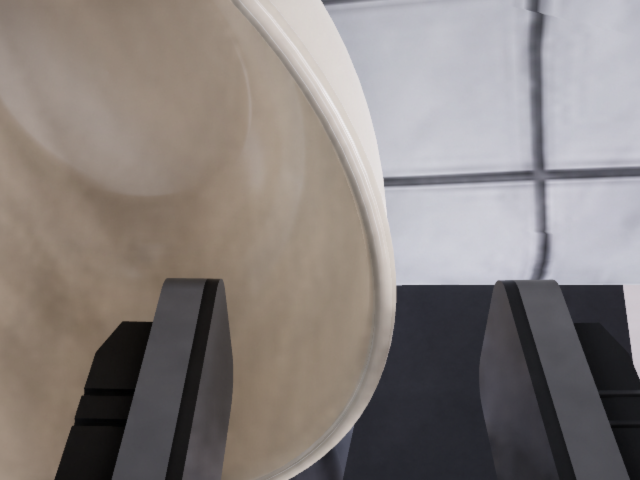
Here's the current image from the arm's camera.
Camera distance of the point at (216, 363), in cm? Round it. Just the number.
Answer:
9
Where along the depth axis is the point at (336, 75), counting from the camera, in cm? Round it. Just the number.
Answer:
8
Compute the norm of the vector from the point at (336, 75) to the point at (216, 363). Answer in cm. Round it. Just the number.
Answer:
4
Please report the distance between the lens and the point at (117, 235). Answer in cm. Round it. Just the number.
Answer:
16
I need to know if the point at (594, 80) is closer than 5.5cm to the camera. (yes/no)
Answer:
No.
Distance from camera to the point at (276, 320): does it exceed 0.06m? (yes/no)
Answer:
Yes.
